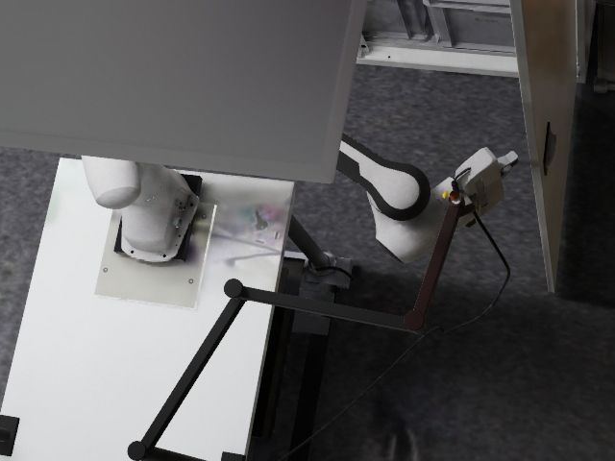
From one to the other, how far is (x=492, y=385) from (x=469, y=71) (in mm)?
926

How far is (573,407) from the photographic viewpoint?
3214mm

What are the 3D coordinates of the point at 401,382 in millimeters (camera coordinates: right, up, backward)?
(261, -424, -3334)

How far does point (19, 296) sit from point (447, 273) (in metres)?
1.31

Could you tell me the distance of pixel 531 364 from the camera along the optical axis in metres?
3.27

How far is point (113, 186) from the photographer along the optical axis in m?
2.38

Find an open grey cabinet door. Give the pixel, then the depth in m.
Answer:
(554, 30), 2.320 m

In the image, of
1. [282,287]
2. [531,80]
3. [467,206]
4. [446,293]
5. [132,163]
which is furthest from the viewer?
[446,293]

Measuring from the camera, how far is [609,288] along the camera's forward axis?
3.28m

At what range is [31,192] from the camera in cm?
375.7

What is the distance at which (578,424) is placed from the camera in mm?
3200

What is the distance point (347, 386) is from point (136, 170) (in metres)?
1.19

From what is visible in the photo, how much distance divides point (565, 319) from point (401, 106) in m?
0.80

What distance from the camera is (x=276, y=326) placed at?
3034 millimetres

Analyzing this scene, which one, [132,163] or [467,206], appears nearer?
[467,206]

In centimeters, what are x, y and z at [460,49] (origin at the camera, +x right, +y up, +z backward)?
(44.7, 52.8, -349.8)

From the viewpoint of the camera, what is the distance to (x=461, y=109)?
3.51 m

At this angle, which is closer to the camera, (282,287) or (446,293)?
(282,287)
